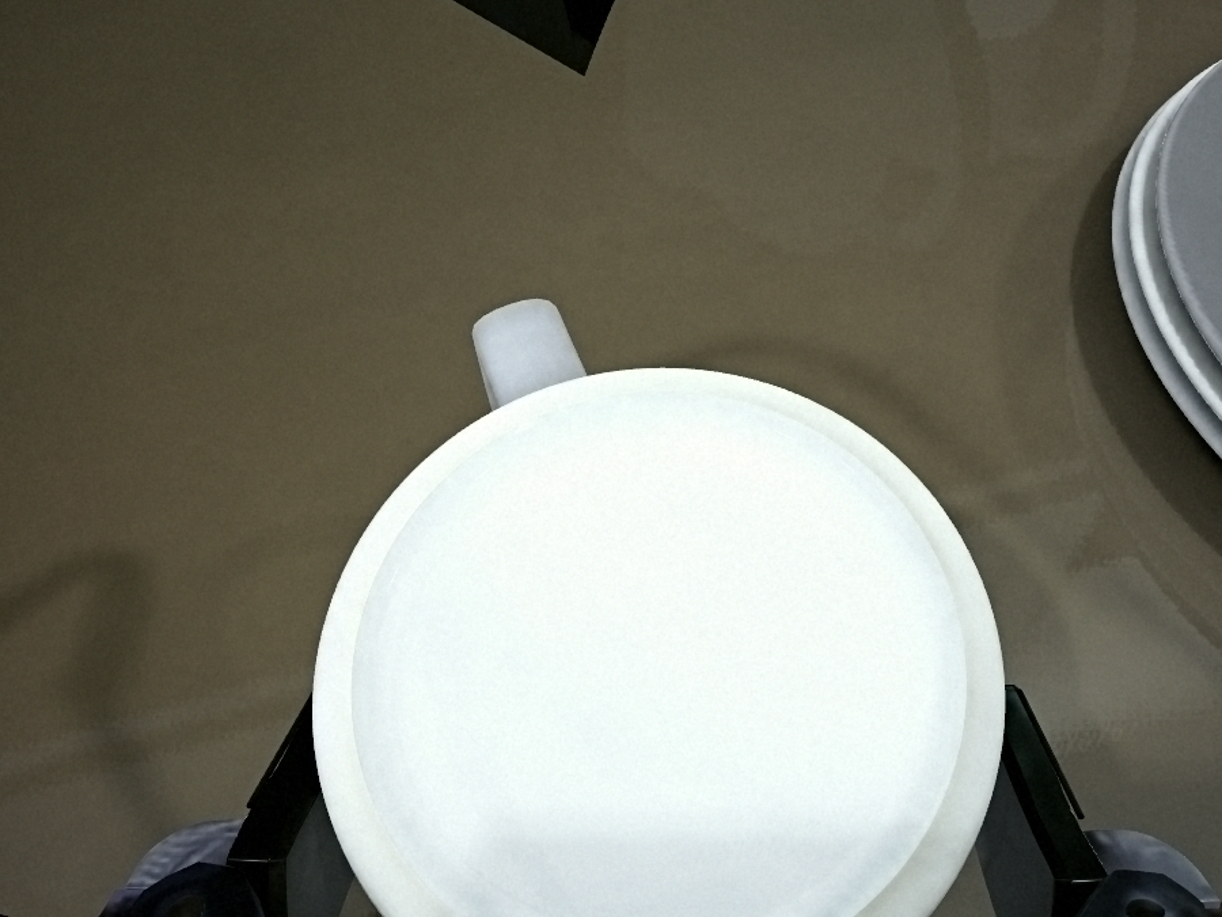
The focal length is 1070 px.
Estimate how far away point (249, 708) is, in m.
0.221
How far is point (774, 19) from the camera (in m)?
0.351
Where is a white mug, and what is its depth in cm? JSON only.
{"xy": [550, 588], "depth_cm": 13.3}
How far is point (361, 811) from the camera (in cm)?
11.5
